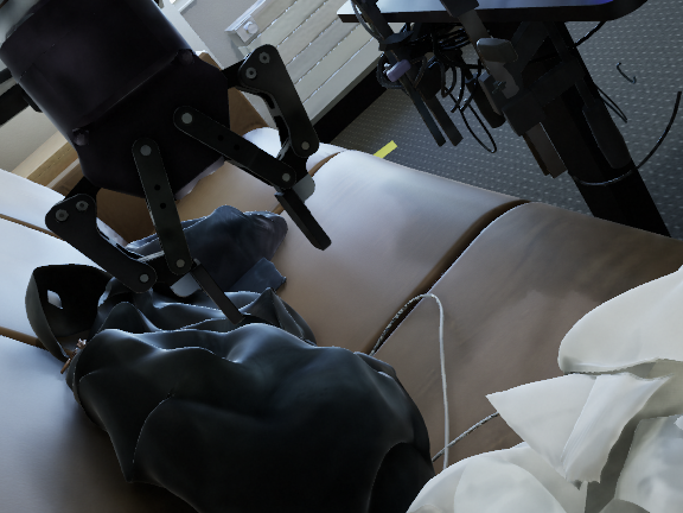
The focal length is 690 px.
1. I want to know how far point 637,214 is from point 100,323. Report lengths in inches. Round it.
29 inches
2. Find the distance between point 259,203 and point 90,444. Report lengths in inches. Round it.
39 inches
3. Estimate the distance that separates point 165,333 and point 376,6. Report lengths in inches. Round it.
21 inches
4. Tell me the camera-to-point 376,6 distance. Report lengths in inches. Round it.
36 inches
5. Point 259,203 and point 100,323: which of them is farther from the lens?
Point 259,203
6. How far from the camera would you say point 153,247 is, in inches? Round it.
47 inches
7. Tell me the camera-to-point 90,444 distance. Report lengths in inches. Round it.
22 inches
